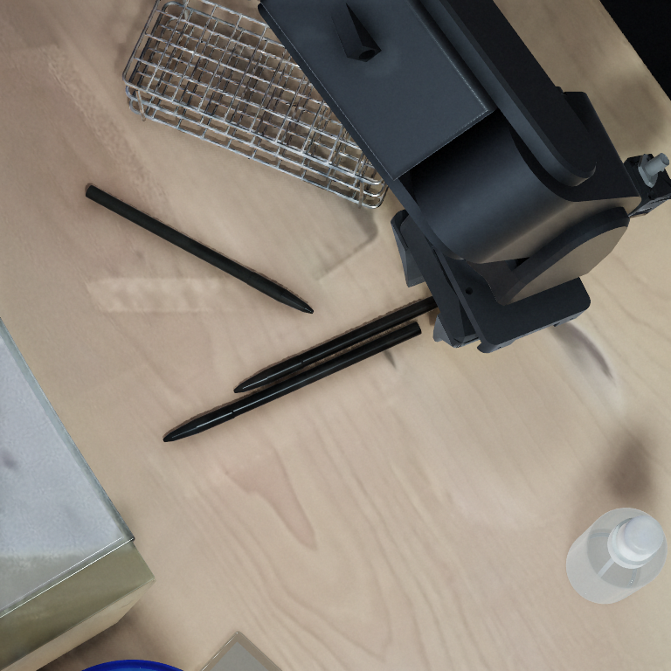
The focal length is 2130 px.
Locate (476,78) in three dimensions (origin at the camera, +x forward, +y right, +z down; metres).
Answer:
(0.926, 0.061, -0.112)

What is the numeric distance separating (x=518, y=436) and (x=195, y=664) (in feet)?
0.715

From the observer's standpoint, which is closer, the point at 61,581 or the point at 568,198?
the point at 568,198

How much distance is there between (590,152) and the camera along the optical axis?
951mm

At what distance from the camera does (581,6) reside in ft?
4.057

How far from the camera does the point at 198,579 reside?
116.4cm

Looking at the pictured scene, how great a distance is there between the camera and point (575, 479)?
3.867 feet

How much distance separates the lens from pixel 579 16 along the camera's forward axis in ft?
4.052

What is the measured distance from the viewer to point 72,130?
3.988 feet

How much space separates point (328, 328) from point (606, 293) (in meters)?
0.158

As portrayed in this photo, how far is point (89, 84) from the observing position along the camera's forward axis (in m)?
1.222

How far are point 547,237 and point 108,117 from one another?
0.333 m

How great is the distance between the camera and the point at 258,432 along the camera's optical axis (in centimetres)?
118.1

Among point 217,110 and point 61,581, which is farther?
point 217,110

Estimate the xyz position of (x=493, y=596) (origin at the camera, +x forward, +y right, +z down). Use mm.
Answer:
(1165, 86, 143)

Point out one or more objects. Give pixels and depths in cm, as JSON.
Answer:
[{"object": "steel wire rack", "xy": [165, 27], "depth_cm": 119.7}, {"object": "black pen", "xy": [285, 370], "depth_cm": 118.2}]

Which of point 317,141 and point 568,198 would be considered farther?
point 317,141

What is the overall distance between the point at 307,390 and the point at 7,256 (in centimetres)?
18.6
